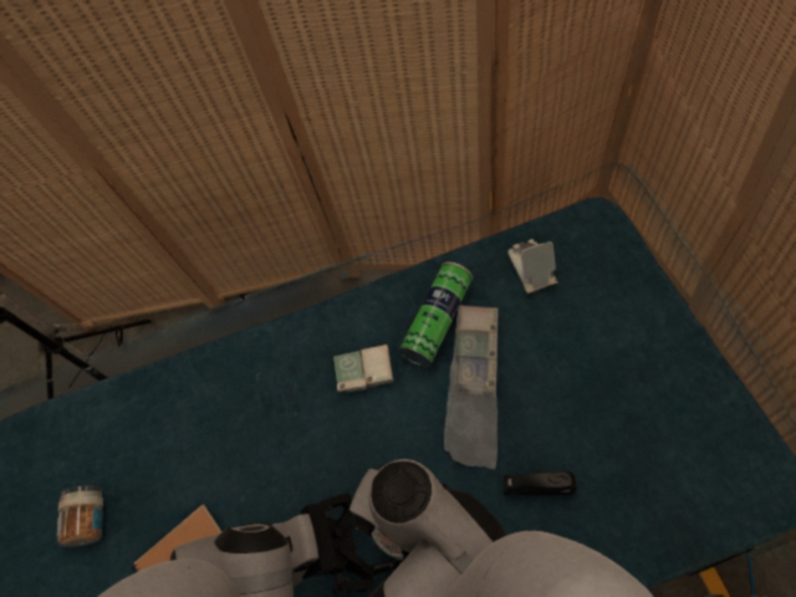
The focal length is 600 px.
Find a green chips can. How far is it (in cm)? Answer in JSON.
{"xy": [433, 323], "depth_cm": 112.0}
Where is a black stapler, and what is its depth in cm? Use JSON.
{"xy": [521, 483], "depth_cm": 98.5}
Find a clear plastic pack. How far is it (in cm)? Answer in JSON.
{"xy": [470, 338], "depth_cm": 112.2}
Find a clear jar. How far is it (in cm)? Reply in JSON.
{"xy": [83, 525], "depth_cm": 101.9}
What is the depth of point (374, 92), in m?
1.38
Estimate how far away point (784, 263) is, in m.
1.39
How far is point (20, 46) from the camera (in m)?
1.19
